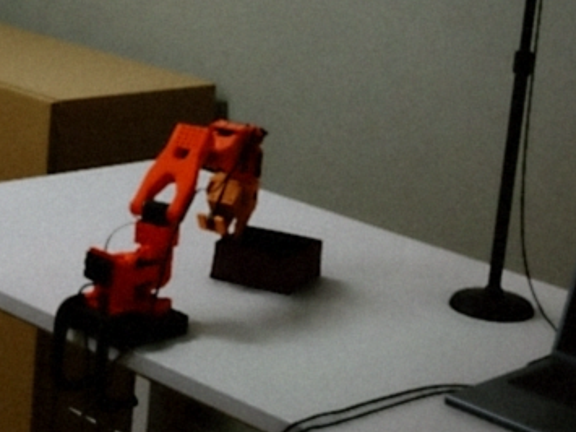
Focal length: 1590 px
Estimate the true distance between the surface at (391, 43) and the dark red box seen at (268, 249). about 0.74 meters
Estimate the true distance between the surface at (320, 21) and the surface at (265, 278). about 0.95 meters
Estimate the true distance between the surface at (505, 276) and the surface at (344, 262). about 0.24 meters
